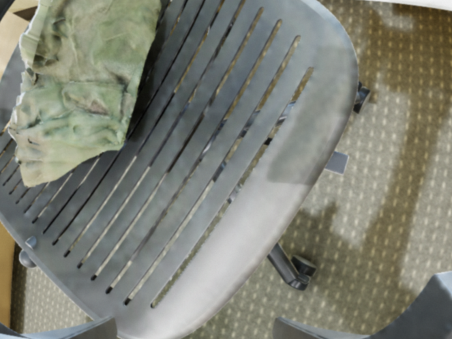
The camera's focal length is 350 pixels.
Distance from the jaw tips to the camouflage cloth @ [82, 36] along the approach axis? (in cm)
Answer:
The forward offset of the camouflage cloth @ [82, 36] from the gripper's fingertips along the gripper's pointing direction is 25.8 cm.
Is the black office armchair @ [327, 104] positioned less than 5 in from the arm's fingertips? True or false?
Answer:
False.
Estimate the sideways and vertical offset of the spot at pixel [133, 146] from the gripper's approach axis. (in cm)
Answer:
To center the spot at pixel [133, 146] on the tool axis, the gripper moves 7.0 cm to the left and 1.5 cm down.
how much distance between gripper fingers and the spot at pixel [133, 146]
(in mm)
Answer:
Measured from the fingertips, the spot at pixel [133, 146] is 267 mm away.
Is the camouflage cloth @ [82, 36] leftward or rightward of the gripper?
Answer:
Compared with the jaws, the camouflage cloth @ [82, 36] is off to the left.
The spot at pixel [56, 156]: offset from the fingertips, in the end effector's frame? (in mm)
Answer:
The fingertips will meet the spot at pixel [56, 156] after a gripper-frame move of 149 mm to the left, 12 mm down and 221 mm forward.
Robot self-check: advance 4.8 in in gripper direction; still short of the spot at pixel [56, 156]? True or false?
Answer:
True.
